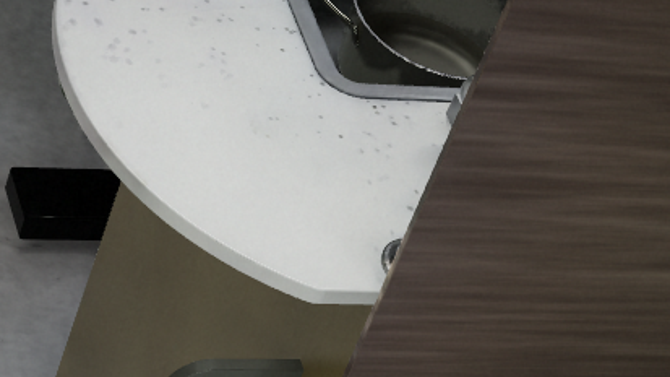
Operator: How far back from the lens is the spot at (148, 130), in feet?
Robot: 5.0 feet
Operator: How far does the camera sit from the spot at (124, 202), in feet?
Robot: 6.3 feet
Operator: From this vantage point, how far off is the spot at (604, 73), in feet?
Robot: 4.6 feet
Operator: Quick one: depth of the spot at (137, 174), in feet?
Robot: 4.9 feet
Operator: Distance of the spot at (490, 228) from camera < 2.1 feet?
Robot: No
Operator: Is the spot at (430, 229) in excess of 2.4 feet from the lens?
Robot: Yes
Operator: Need depth of the spot at (463, 350) from the camera. [feet]
Robot: 5.1 feet
Operator: How far from the spot at (137, 174) is the spot at (463, 350), in feet?
Robot: 0.7 feet
